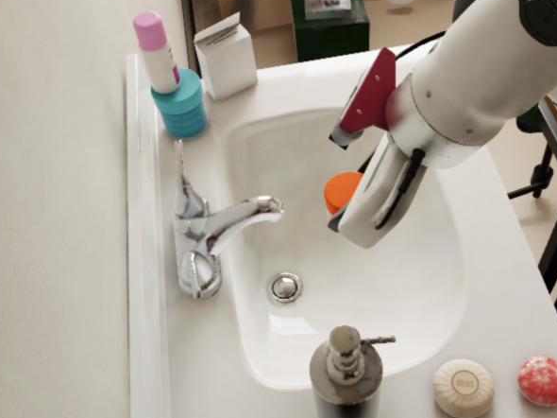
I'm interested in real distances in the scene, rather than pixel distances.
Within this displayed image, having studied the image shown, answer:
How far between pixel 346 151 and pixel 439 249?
21.8 cm

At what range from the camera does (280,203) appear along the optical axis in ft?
2.636

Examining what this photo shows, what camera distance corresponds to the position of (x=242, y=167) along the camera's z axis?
3.232 feet

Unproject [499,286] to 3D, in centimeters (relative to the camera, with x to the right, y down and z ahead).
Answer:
(25.7, 8.9, 77.5)

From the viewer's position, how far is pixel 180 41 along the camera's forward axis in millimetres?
2008

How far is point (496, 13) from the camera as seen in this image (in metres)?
0.454

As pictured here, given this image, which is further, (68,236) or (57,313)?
(68,236)

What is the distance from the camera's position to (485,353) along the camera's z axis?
729 millimetres

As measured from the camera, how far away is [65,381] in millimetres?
500

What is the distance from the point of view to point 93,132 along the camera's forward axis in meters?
0.732

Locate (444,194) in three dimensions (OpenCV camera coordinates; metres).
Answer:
(0.213, -0.019, 0.862)

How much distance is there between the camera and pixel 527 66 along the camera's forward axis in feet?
1.493

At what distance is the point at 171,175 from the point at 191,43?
4.992 ft

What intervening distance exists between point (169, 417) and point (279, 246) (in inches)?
13.40

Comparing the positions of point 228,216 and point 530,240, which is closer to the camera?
point 228,216

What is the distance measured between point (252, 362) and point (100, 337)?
0.230 m

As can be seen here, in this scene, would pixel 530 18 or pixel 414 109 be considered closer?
pixel 530 18

